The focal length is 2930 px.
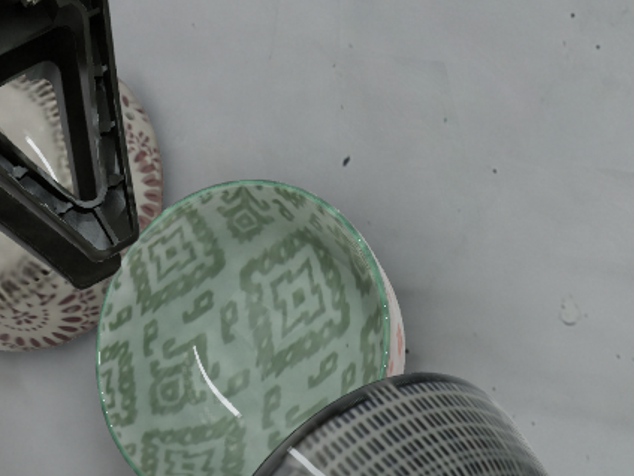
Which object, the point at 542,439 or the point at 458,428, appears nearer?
the point at 458,428

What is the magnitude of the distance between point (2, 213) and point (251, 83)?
1.081ft

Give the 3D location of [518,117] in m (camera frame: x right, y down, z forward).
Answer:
(0.070, -0.042, 1.021)

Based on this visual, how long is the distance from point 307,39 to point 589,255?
0.141 meters

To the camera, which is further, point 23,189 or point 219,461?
point 219,461

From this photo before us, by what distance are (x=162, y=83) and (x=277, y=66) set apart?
0.049 meters

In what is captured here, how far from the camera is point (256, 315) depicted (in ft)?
3.413

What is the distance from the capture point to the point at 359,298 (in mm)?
1017

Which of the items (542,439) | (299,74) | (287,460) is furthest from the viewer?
(299,74)

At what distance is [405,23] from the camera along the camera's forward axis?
3.439 ft

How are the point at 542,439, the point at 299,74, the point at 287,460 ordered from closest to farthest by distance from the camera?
the point at 287,460 → the point at 542,439 → the point at 299,74

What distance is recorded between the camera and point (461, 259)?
3.356ft

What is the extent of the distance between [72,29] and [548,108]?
1.018 ft

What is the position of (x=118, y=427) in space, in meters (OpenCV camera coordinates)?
(-0.068, 0.065, 1.012)

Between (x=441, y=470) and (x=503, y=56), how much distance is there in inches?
13.24

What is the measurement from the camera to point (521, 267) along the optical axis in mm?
1011

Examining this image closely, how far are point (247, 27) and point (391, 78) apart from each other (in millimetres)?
65

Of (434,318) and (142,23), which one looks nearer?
(434,318)

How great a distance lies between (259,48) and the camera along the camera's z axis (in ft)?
3.530

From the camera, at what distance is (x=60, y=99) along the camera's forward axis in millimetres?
773

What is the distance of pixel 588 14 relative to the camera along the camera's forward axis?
101.4 centimetres

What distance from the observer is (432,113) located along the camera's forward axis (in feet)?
3.403

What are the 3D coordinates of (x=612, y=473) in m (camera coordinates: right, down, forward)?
(0.099, 0.079, 0.983)
